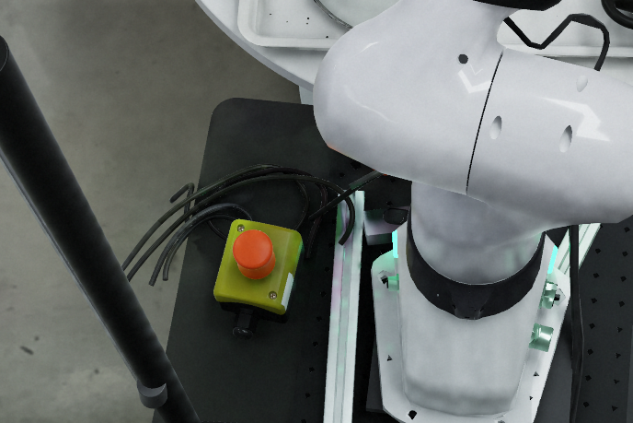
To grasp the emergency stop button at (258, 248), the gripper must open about 4 cm.
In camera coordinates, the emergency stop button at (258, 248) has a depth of 127 cm.
